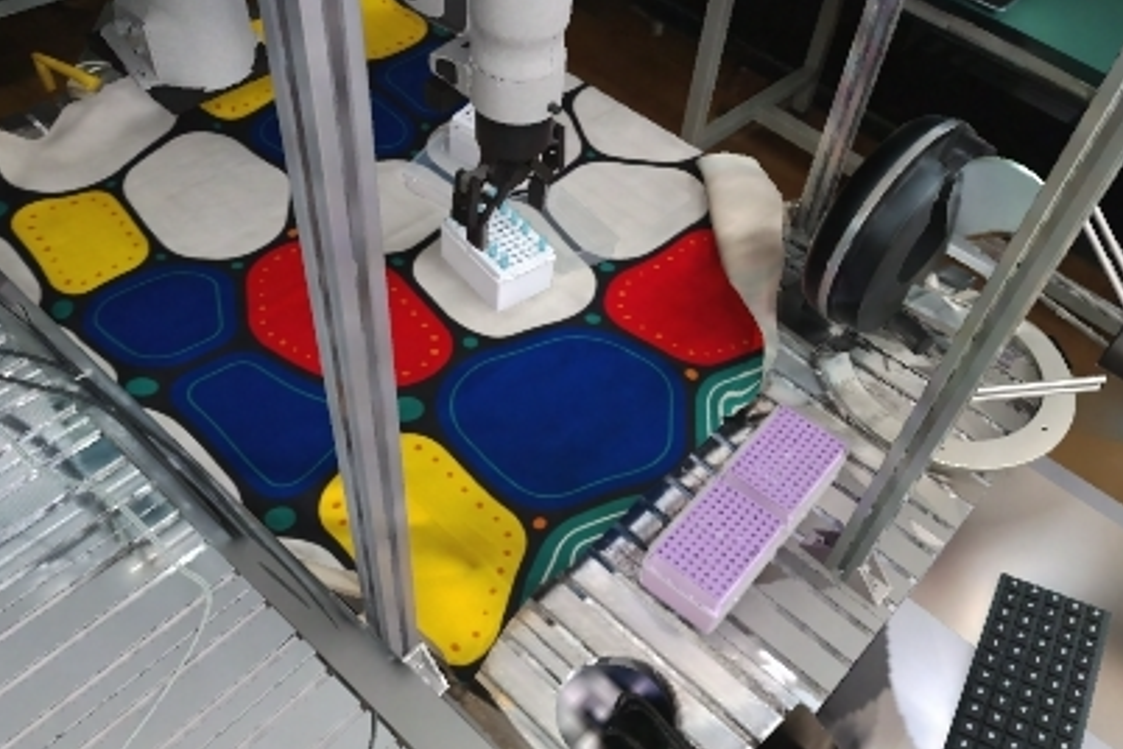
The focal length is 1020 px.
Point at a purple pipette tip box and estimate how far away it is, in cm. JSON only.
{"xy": [775, 456], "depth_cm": 99.3}
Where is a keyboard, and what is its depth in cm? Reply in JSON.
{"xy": [1046, 669], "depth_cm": 93.0}
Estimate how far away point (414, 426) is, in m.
1.052
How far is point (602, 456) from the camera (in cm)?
104.8
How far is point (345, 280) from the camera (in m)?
0.506
